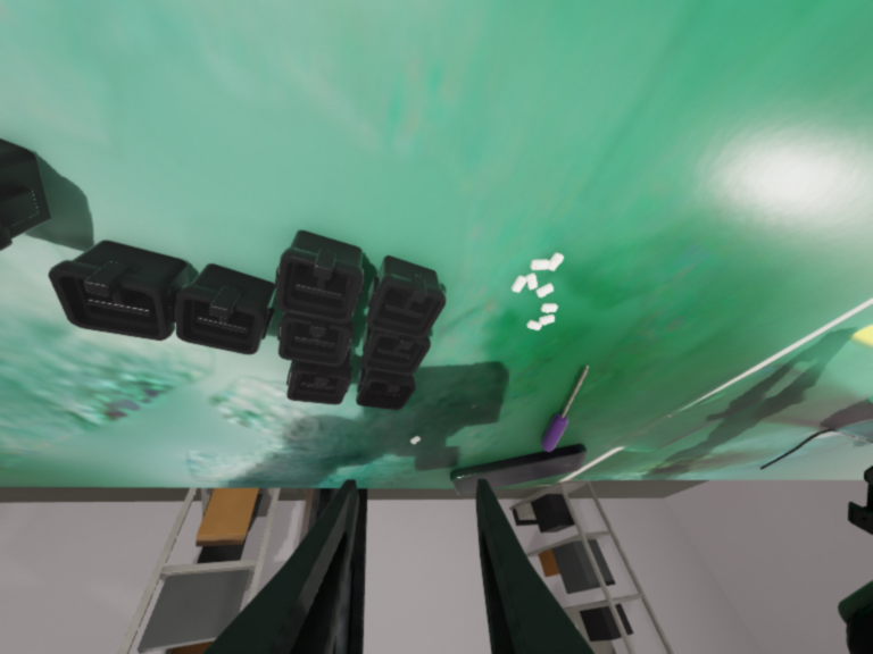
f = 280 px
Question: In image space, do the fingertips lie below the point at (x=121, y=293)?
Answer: yes

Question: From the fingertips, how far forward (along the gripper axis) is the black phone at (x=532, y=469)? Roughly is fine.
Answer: about 15 cm

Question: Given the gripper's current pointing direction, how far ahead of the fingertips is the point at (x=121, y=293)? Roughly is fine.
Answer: about 3 cm

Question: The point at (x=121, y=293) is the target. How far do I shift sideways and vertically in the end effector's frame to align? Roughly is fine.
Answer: 11 cm left / 7 cm up

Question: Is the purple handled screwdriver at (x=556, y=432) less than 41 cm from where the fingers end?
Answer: yes

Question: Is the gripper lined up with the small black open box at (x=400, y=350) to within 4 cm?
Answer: yes

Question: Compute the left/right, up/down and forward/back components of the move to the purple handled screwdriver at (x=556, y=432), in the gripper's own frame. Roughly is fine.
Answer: 12 cm right / 11 cm down / 12 cm forward

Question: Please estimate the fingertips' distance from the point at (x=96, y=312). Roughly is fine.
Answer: about 14 cm

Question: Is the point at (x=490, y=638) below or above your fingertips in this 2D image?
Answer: below

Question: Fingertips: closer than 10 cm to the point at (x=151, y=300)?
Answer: no

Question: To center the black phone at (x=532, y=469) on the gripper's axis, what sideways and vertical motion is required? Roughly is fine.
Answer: 12 cm right / 21 cm down

